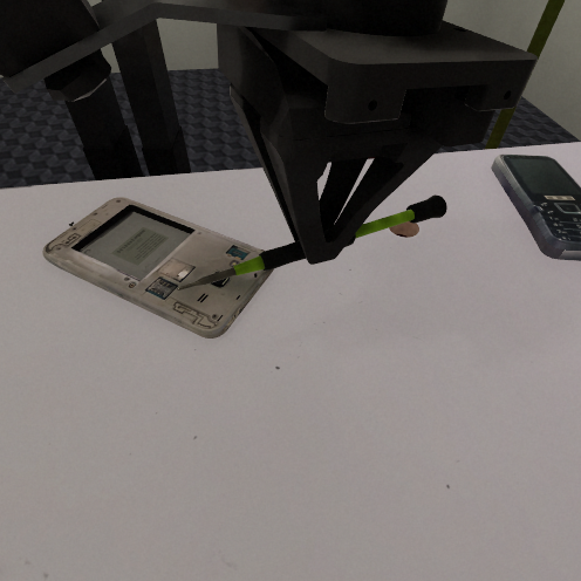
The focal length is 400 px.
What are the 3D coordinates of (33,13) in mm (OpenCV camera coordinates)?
(-55, -60, 85)

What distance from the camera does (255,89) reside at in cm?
12.7

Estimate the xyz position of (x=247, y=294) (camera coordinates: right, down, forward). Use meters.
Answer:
(-0.025, 0.002, 0.242)

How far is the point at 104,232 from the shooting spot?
0.931ft

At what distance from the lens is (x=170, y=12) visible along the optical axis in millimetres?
93

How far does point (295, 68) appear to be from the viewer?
129mm

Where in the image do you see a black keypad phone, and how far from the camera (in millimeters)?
(568, 217), 271 millimeters

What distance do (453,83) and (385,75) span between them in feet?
0.071

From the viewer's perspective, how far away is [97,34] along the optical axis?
0.091m

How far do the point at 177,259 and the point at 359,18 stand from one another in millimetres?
191

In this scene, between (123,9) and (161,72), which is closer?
(123,9)

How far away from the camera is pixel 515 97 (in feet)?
0.347

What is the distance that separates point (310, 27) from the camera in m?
0.098

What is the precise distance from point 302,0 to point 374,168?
70mm

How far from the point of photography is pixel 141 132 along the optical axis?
63.2cm

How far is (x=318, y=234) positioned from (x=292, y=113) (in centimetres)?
6.6

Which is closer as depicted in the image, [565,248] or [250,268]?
[250,268]
